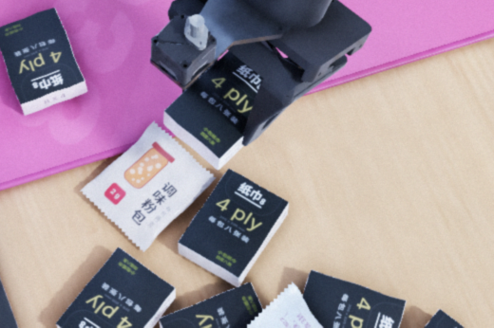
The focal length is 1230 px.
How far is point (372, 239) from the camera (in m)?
0.817
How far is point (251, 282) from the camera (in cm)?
80.5
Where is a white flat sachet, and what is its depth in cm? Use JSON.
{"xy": [145, 200], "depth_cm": 82.1}
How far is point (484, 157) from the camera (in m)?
0.843
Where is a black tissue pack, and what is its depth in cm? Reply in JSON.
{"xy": [43, 85], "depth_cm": 84.2}
